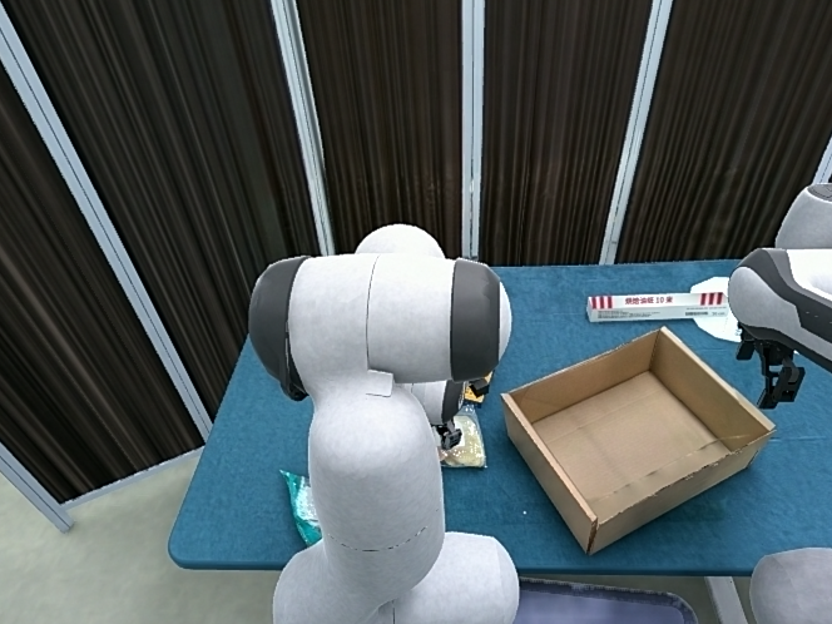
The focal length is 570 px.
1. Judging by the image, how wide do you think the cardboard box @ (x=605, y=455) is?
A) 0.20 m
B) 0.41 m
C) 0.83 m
B
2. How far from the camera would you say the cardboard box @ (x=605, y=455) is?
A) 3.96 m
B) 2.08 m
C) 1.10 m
C
